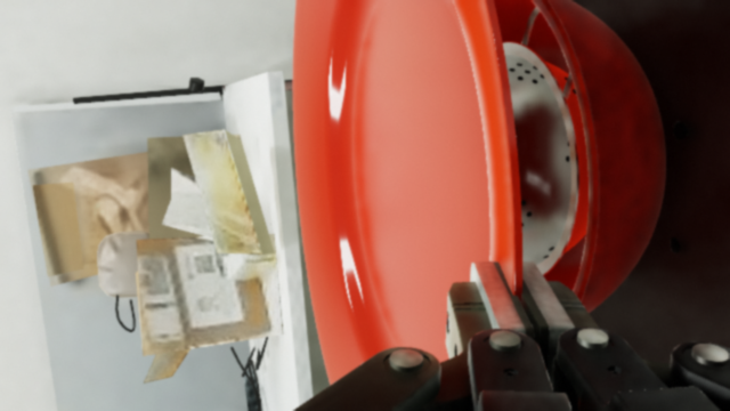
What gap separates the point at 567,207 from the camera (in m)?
0.30

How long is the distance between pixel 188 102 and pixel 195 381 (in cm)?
79.4

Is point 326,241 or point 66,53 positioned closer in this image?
point 326,241

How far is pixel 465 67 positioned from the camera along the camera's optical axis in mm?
205

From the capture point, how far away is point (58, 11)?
5.684ft

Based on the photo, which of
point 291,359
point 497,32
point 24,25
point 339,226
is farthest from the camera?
point 24,25

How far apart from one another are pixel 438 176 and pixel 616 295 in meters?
0.12

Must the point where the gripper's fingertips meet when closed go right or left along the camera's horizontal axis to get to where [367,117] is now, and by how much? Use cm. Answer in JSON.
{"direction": "left", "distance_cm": 3.1}

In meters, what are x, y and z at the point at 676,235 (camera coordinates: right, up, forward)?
(0.119, -0.012, 0.260)

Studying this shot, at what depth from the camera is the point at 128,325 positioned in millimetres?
1877

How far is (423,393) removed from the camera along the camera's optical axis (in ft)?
0.36

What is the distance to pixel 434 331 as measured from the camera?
0.826 feet

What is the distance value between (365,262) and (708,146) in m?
0.16

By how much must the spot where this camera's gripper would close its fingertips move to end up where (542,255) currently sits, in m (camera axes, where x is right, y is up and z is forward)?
(0.044, 0.001, 0.128)

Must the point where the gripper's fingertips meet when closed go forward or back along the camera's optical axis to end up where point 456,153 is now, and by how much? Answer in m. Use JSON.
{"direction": "forward", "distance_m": 0.050}

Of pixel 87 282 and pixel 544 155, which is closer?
pixel 544 155

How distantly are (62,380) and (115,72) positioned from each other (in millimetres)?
844

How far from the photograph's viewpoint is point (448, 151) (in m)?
0.22

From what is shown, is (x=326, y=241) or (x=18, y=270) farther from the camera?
(x=18, y=270)

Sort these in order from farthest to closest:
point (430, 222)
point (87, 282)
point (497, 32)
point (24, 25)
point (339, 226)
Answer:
point (87, 282)
point (24, 25)
point (339, 226)
point (430, 222)
point (497, 32)

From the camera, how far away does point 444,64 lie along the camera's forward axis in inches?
8.70

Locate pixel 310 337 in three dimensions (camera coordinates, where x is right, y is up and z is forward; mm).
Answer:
(-163, -397, 2049)

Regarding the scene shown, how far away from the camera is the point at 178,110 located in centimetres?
183.8

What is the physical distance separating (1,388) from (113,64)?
0.91 meters

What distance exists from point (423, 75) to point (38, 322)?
185.1 centimetres

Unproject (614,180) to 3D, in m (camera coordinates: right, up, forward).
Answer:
(0.080, 0.008, 0.218)

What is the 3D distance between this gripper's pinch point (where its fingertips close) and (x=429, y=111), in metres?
0.09
